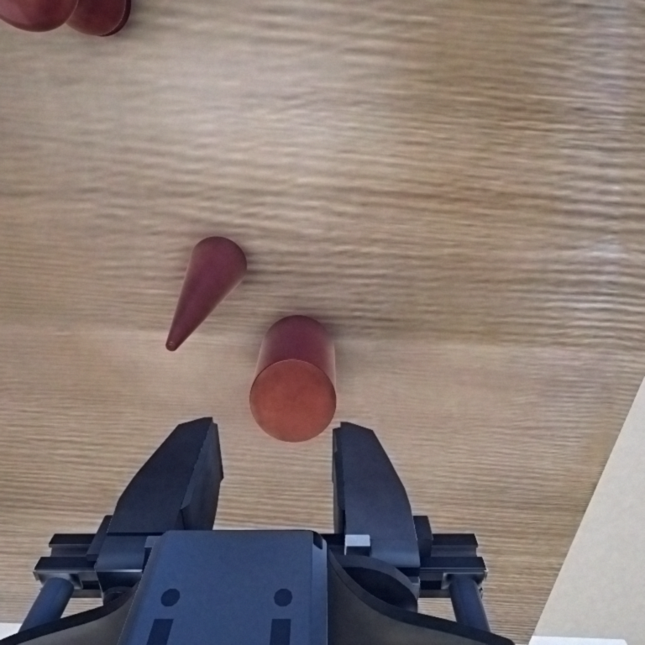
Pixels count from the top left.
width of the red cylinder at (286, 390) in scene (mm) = 33
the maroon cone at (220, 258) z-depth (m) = 0.19
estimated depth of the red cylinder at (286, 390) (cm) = 20
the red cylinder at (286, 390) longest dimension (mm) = 56
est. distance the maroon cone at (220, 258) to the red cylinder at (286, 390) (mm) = 59
